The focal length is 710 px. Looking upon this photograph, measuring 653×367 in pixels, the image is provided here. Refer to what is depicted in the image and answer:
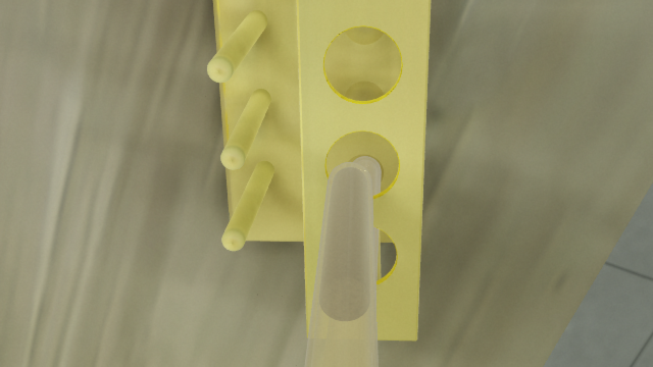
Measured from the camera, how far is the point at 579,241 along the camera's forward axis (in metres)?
0.321

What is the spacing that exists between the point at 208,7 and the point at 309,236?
0.378 ft

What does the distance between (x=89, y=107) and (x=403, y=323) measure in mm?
168

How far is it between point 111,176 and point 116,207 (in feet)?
0.050

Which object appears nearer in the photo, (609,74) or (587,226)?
(609,74)

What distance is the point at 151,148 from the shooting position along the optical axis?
0.315m

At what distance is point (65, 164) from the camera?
321 mm

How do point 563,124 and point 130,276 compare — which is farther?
point 130,276

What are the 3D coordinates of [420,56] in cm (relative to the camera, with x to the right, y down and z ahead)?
(2.7, -3.7, 20.6)

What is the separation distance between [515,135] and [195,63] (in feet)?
0.458

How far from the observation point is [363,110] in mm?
213

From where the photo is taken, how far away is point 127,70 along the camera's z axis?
30.2 centimetres

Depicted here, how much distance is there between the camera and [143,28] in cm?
29.4

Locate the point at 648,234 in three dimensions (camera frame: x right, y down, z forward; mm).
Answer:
(512, 82, 1125)

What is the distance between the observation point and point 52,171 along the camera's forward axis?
12.69 inches

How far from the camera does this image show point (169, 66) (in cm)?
30.0

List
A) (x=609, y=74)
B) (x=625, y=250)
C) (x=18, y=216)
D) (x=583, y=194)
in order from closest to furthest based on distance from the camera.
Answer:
(x=609, y=74) < (x=583, y=194) < (x=18, y=216) < (x=625, y=250)

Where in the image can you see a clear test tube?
(346, 292)
